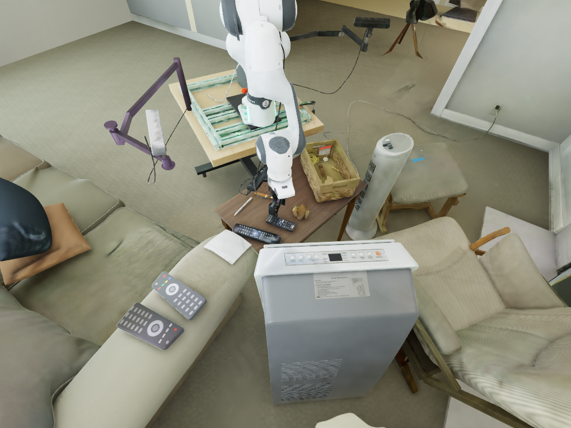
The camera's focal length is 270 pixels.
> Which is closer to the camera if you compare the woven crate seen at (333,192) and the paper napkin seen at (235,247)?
The paper napkin, I think.
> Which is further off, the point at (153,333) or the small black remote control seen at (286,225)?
The small black remote control seen at (286,225), by depth.
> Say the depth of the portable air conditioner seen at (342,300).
Maybe 778 millimeters.
